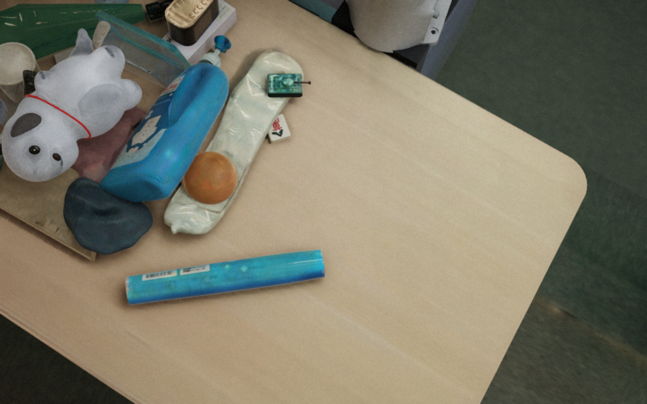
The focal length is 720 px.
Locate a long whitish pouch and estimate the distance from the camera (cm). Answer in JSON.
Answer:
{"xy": [247, 97], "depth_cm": 117.3}

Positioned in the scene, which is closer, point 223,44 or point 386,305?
point 386,305

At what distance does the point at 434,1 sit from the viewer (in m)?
1.175

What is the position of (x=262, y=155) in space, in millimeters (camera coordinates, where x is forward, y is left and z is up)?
(1167, 99, 75)

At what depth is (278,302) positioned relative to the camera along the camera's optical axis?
3.558 feet

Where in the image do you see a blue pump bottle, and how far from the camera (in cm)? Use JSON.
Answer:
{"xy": [181, 131], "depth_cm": 105.3}

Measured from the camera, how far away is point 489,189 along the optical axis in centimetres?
116.8

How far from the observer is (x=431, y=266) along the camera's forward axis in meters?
1.118

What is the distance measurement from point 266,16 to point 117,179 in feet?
1.343

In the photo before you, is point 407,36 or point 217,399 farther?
point 407,36

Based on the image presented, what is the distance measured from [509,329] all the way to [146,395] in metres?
0.545

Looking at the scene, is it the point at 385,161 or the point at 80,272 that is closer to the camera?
the point at 80,272

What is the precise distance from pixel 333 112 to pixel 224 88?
0.196 m

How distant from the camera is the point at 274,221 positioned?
3.704 ft

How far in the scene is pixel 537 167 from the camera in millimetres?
1187

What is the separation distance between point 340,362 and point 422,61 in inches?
25.40

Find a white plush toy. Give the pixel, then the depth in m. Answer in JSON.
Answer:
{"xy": [82, 96], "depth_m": 1.027}

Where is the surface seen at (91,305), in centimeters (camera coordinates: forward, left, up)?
(106.7, 34.5, -15.4)

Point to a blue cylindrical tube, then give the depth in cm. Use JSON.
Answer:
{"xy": [210, 283], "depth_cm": 104.6}

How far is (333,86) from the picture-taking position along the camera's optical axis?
3.996 ft

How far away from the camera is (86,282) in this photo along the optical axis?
107.9cm
